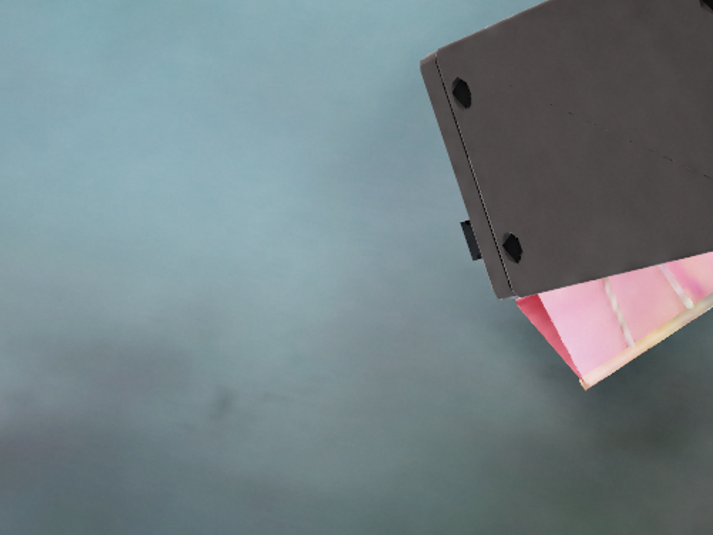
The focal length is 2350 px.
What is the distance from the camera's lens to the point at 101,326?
55.5 cm

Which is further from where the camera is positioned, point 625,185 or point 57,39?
point 57,39

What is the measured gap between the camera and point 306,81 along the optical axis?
23.11 inches

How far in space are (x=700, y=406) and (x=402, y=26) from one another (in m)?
0.13

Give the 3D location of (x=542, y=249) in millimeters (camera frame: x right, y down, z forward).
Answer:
(30, -3, 380)

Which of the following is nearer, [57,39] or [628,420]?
[628,420]

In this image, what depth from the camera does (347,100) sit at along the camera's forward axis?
58.3 cm

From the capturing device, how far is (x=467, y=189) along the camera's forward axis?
1.291ft

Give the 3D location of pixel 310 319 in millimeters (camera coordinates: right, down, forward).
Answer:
(-11, 12, 553)

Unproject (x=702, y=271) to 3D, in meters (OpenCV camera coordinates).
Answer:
(0.076, 0.001, 0.516)

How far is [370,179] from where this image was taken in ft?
1.87

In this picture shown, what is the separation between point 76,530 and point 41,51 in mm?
134

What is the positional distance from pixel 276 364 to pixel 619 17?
21.8cm

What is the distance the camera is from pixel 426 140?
1.890 ft

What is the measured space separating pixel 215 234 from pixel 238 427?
0.173ft

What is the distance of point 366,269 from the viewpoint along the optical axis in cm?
55.9

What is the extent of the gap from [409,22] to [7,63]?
10.2 cm

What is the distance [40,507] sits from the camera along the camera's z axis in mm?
533

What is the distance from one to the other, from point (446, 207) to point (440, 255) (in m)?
0.01

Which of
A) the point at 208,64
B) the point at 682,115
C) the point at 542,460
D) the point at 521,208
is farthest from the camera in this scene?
the point at 208,64

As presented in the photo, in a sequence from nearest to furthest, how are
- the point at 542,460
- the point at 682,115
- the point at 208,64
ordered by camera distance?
the point at 682,115, the point at 542,460, the point at 208,64

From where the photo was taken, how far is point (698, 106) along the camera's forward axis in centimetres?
33.6

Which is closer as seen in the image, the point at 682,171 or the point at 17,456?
the point at 682,171
